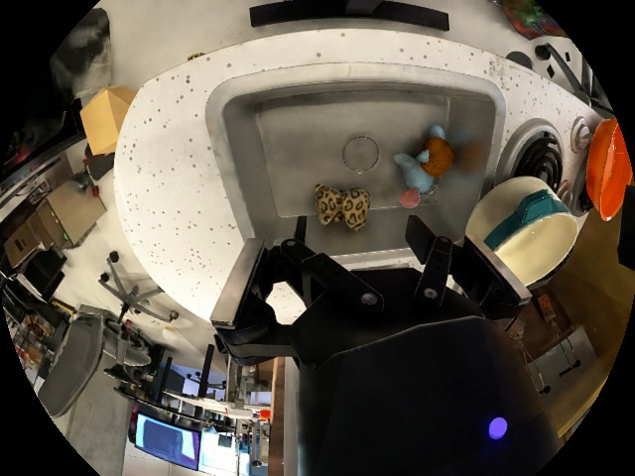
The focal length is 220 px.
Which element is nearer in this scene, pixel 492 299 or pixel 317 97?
pixel 492 299

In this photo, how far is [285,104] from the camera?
0.189 meters

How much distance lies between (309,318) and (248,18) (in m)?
0.784

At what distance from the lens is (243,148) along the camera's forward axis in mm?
174

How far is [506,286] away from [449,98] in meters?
0.204

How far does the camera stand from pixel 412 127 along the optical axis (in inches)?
7.99

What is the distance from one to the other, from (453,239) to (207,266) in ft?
0.928

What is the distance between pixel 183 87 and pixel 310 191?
6.83 inches

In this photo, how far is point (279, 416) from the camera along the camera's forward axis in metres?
0.242

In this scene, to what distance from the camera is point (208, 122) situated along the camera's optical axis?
0.136m

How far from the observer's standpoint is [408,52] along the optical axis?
10.8 centimetres

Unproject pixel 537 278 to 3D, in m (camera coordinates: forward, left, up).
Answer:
(0.162, -0.252, -0.046)

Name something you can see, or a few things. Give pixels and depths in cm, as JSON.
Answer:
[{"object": "spotted beige plush toy", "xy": [357, 204], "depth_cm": 22.3}, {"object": "cardboard box", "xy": [80, 213], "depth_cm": 60.6}, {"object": "chair", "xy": [93, 337], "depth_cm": 63.3}]

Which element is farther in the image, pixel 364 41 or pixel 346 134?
pixel 346 134

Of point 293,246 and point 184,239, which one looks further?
point 184,239

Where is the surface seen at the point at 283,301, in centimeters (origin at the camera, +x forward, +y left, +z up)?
(27.5, 4.4, -8.2)

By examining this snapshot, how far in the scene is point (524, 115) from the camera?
0.403 feet

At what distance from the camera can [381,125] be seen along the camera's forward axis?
0.670 feet
